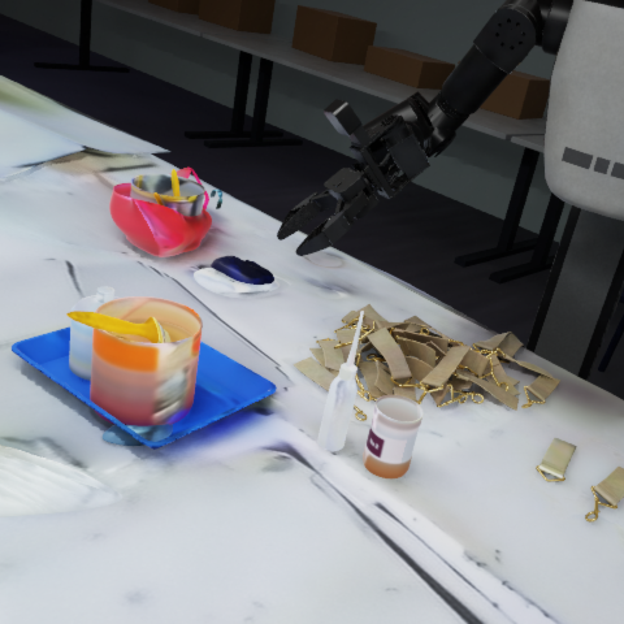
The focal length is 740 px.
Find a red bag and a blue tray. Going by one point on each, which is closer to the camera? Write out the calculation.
Red bag: pixel (151, 220), depth ≈ 134.5 cm
Blue tray: pixel (233, 381), depth ≈ 105.4 cm
Depths: 105.4 < 134.5
Answer: blue tray
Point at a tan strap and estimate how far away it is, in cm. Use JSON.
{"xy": [475, 359], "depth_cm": 123.6}
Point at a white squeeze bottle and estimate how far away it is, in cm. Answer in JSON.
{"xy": [346, 394], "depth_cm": 93.1}
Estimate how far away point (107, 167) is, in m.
1.858
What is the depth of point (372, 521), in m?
0.859
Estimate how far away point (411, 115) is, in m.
1.225
